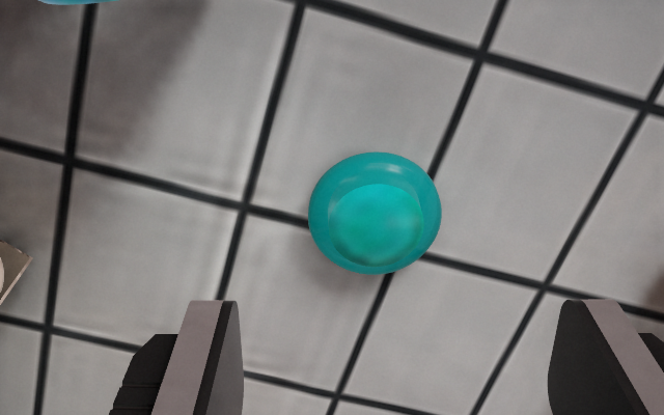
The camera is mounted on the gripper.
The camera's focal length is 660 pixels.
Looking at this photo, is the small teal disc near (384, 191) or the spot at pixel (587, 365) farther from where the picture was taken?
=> the small teal disc near (384, 191)
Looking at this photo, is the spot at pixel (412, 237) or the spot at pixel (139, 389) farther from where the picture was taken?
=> the spot at pixel (412, 237)
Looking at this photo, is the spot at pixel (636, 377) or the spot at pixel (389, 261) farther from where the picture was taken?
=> the spot at pixel (389, 261)
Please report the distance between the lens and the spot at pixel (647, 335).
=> 9.9 cm
